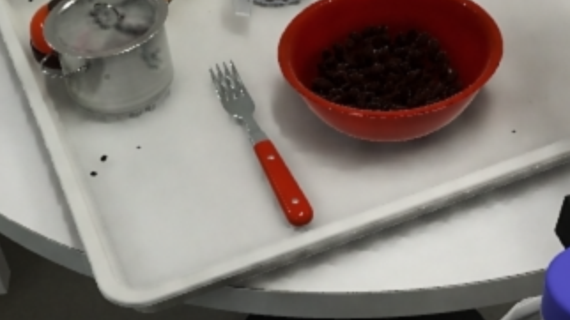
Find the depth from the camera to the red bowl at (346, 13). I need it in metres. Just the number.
0.803
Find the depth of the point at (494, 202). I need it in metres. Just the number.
0.704
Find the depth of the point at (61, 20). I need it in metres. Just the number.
0.790
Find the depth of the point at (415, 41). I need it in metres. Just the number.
0.809
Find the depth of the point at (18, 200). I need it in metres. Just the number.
0.743
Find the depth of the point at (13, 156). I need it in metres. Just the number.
0.781
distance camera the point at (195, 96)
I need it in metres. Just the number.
0.810
